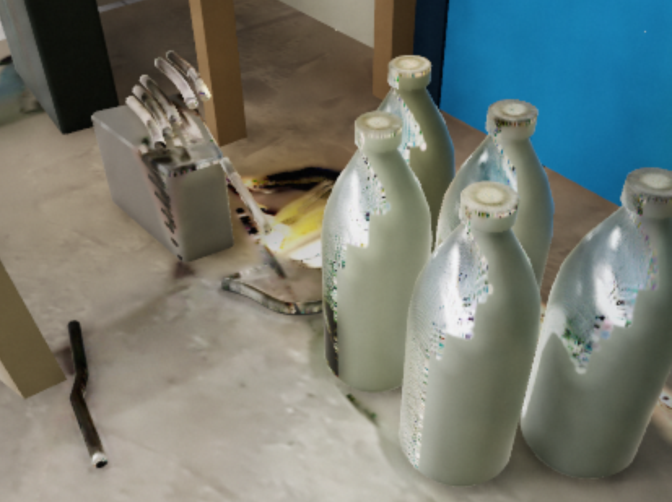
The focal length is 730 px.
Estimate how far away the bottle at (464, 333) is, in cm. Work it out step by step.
True size ~ 8.5 cm
Opposite edges: (406, 329), (538, 339)
Apparent size = sqrt((538 - 406)**2 + (339 - 329)**2) = 132 px
Depth = focal length * true size / apparent size = 730 * 8.5 / 132 = 47.0 cm
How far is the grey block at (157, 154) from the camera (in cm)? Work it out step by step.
True size ~ 20.8 cm
Opposite edges: (125, 100), (215, 253)
Apparent size = sqrt((215 - 125)**2 + (253 - 100)**2) = 178 px
Depth = focal length * true size / apparent size = 730 * 20.8 / 178 = 85.3 cm
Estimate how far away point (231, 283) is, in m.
0.76
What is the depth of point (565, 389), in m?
0.52
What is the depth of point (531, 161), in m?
0.53
